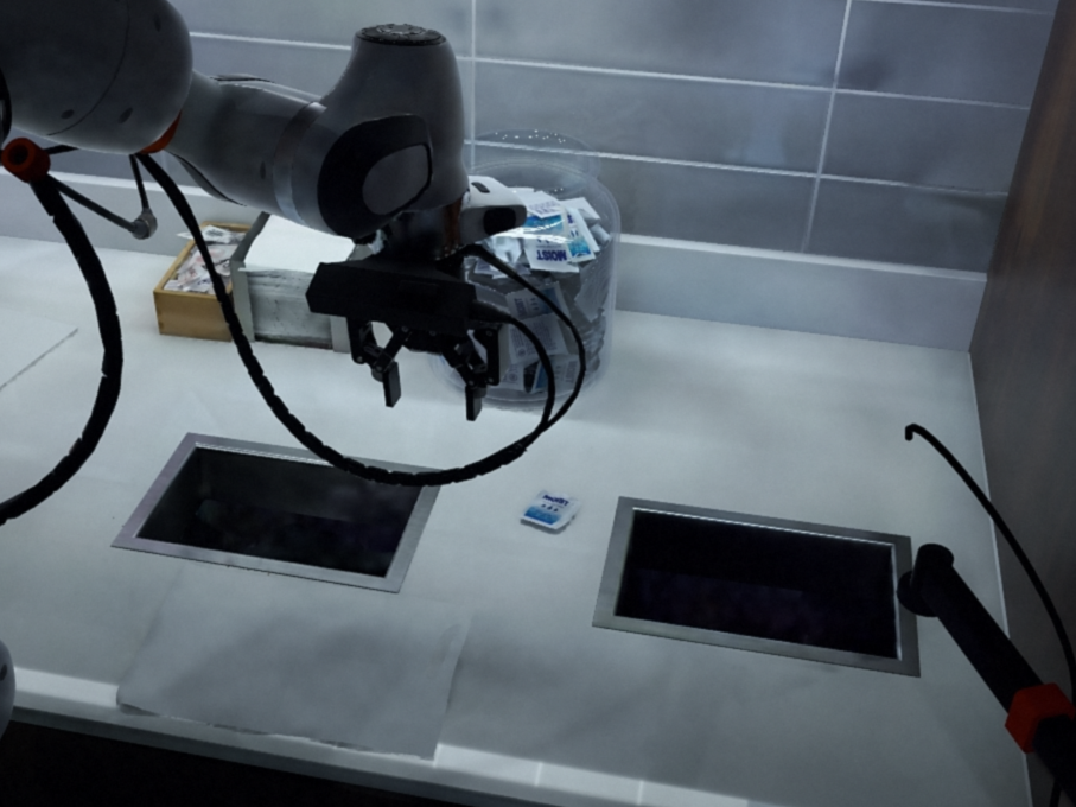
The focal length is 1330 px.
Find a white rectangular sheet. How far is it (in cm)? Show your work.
Pixel: (293, 643)
Opposite edges: (147, 634), (450, 681)
Span in pixels = sqrt((450 - 147)^2 + (681 - 634)^2) = 307 px
Real span ≈ 27.7 cm
Distance from the camera = focal length * real span / span in pixels = 1330 * 27.7 / 307 = 120.0 cm
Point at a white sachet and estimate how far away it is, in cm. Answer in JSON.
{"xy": [554, 516], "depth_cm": 131.9}
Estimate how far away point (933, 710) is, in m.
1.129
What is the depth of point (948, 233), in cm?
151.6
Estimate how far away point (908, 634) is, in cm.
120.0
